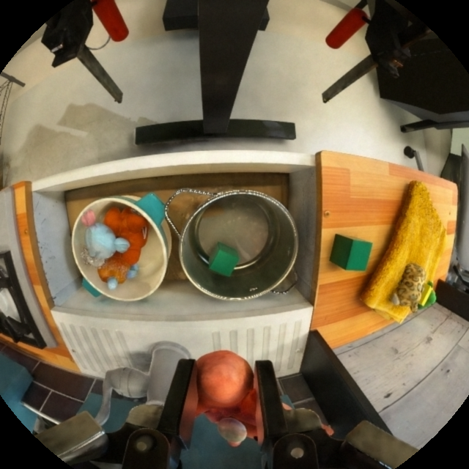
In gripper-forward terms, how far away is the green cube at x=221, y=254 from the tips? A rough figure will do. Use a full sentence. Counting only the direction the gripper points, the green cube at x=221, y=254 is ahead of the jaw tips by 17 centimeters.
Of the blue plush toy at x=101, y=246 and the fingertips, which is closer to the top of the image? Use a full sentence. The blue plush toy at x=101, y=246 is nearer the top of the image than the fingertips.
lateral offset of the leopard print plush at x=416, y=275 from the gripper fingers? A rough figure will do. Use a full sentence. Centering the tool tip on the leopard print plush at x=416, y=275 calls for a sideways translation of 23 centimeters right.
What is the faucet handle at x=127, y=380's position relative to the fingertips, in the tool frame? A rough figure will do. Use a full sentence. In the end effector's own frame, reaching the faucet handle at x=127, y=380 takes a move of 9 centimeters left, 8 centimeters down and 4 centimeters forward.
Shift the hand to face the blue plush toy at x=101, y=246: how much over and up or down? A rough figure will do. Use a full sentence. The gripper is lined up with the blue plush toy at x=101, y=246 once it moves 14 centimeters left and 3 centimeters up.
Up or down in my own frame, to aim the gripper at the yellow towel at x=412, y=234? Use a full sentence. For pointing at the yellow towel at x=412, y=234, the required vertical shift in the tool frame is up.
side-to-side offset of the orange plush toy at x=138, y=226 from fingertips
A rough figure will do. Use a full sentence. I need to move sideways to line up with the orange plush toy at x=138, y=226, and the move is 10 centimeters left.
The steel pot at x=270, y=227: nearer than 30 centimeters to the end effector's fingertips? yep
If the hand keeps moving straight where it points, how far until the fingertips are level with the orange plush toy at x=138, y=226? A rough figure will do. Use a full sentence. Counting only the direction the gripper points, the orange plush toy at x=138, y=226 is ahead of the jaw tips by 12 centimeters.
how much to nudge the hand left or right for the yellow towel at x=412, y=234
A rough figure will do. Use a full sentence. Taken left-right from the claw, the yellow towel at x=412, y=234 is located 22 centimeters right.
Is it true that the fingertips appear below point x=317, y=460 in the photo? Nope.
